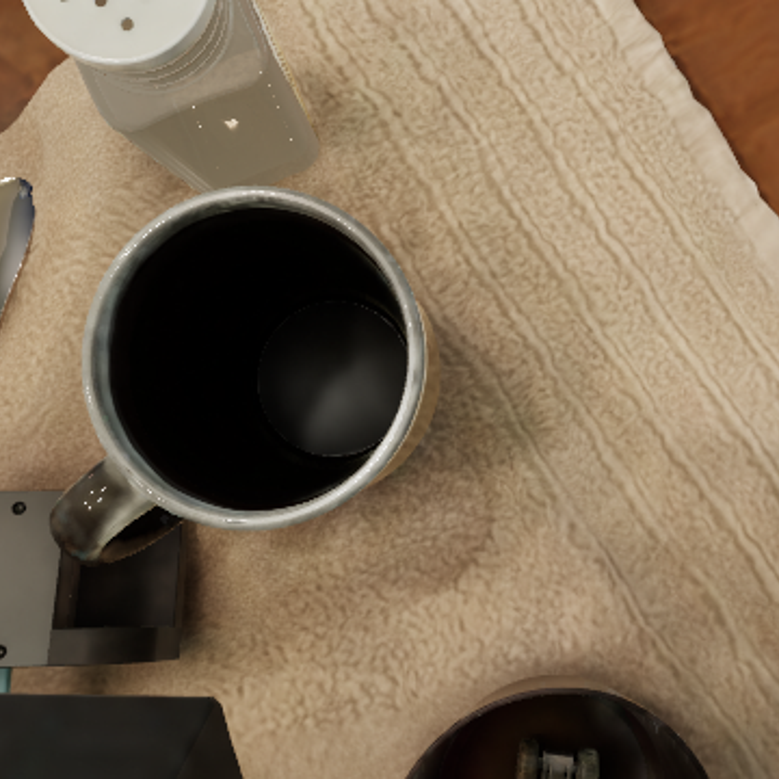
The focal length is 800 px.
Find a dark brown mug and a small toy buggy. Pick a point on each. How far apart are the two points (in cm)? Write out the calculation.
Dark brown mug: pixel (284, 399), depth: about 25.1 cm
Small toy buggy: pixel (591, 769), depth: about 23.3 cm
Difference across the image: about 14.3 cm
Depth difference = 25.1 - 23.3 = 1.8 cm
Distance = sqrt(difference across the image^2 + depth difference^2) = sqrt(14.3^2 + 1.8^2) = 14.4 cm
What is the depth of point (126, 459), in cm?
17.1
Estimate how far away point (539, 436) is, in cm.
25.0
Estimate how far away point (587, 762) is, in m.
0.234
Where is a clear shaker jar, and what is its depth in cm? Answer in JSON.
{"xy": [204, 130], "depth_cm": 19.9}
